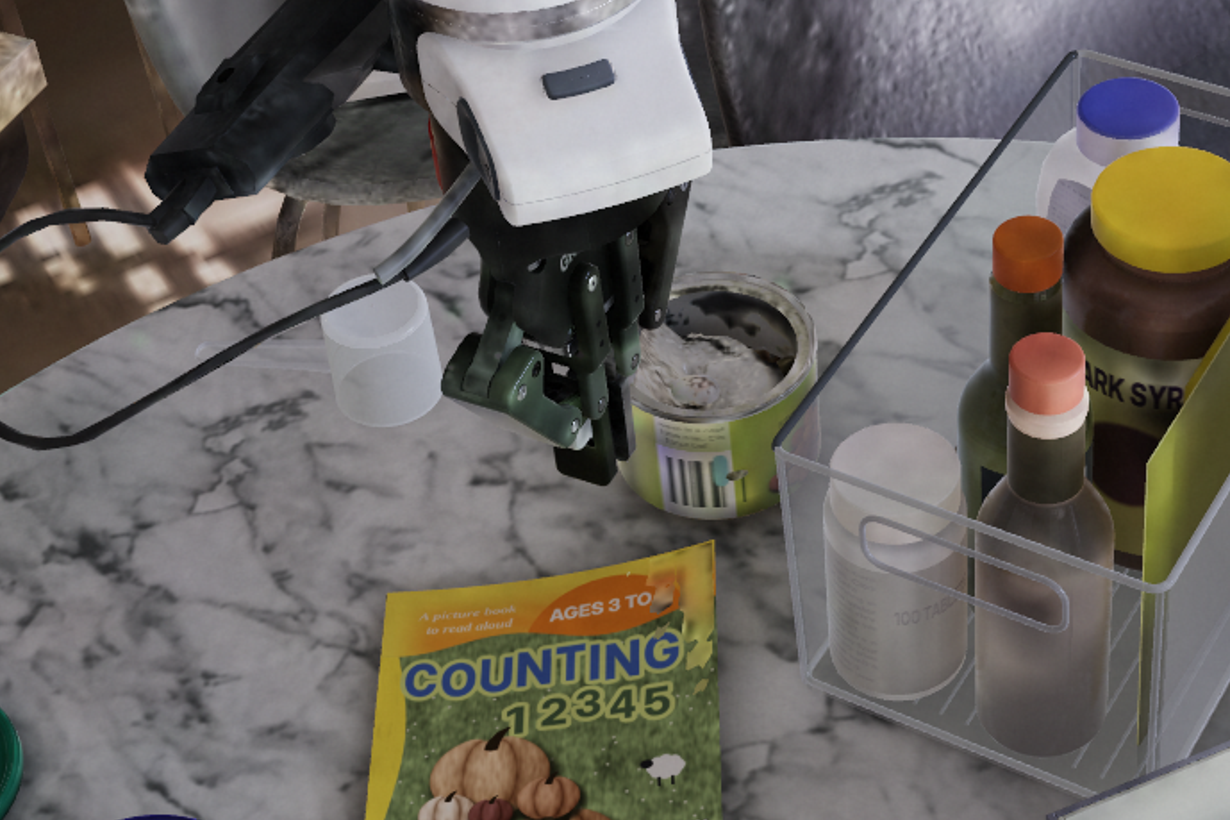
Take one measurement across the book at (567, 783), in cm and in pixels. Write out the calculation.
Actual span ≈ 12.9 cm
Edges: (367, 789), (720, 779)
Span in the image = √((720 − 367)² + (789 − 779)²) = 353 px
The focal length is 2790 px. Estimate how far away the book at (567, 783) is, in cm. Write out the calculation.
Depth = focal length × actual span ÷ span in the image = 2790 × 12.9 ÷ 353 = 102.0 cm
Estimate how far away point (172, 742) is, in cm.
105.3
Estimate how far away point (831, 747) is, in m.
1.022
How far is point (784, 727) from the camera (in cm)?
103.1
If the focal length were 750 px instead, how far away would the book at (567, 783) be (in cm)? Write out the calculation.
Depth = focal length × actual span ÷ span in the image = 750 × 12.9 ÷ 353 = 27.4 cm
